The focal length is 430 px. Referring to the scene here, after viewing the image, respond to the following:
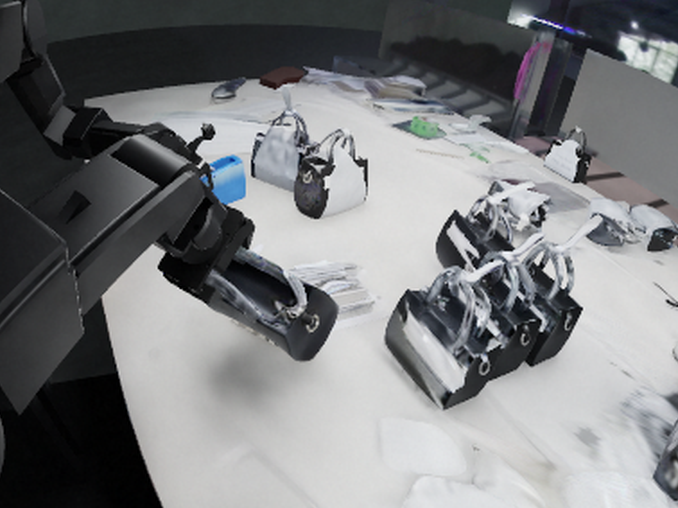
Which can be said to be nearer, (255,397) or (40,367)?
(40,367)

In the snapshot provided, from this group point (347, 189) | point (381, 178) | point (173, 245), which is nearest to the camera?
point (173, 245)

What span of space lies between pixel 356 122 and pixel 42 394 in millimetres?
1623

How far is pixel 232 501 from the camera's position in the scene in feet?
1.72

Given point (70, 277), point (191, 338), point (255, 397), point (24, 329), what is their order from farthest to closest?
point (191, 338) → point (255, 397) → point (70, 277) → point (24, 329)

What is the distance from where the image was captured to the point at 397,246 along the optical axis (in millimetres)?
1103

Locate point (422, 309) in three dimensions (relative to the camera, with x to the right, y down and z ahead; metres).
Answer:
(0.136, 0.091, 0.695)

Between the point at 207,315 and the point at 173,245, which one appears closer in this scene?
the point at 173,245

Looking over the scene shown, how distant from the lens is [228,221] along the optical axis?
0.48 m

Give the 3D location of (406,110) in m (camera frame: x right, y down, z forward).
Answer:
(0.341, -0.762, 2.191)

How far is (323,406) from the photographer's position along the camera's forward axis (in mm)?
681

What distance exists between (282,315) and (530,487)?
18.36 inches

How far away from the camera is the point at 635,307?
101.2 cm

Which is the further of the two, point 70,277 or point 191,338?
point 191,338

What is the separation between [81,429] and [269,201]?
2.858ft

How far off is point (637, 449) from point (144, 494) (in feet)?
3.78

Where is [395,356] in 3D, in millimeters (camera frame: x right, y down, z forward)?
(103, 189, 780)

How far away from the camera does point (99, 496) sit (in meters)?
0.89

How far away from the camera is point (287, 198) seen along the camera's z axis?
1.25 metres

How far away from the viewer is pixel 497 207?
0.87 metres

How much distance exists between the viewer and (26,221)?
0.655 ft

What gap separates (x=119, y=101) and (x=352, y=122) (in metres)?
1.20

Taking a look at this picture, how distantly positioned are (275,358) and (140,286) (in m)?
0.35
